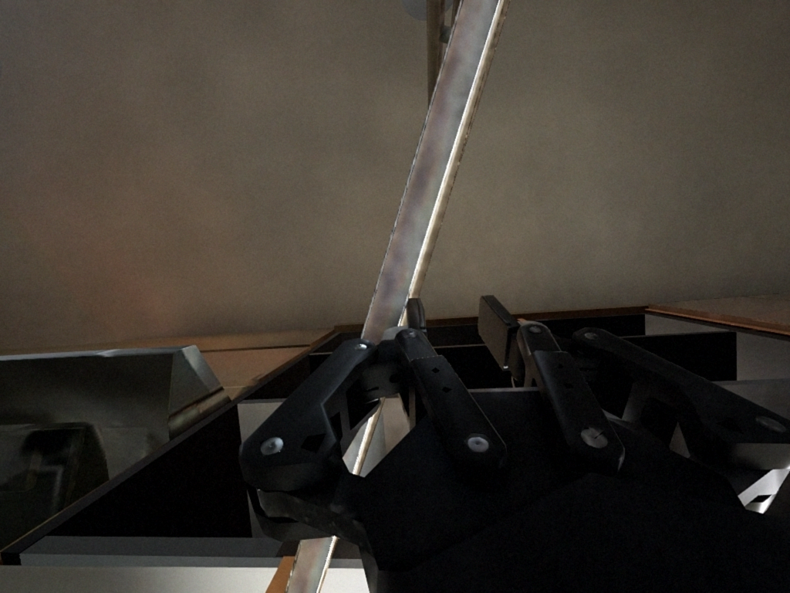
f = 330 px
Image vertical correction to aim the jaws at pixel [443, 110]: up
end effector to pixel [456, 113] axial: 0.5 inches
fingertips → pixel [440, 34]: 7.7 inches
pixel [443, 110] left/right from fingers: left by 0.3 inches
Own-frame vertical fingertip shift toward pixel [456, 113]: up
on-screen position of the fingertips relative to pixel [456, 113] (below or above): below
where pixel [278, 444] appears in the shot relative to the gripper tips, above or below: below
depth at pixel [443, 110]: 5.8 inches
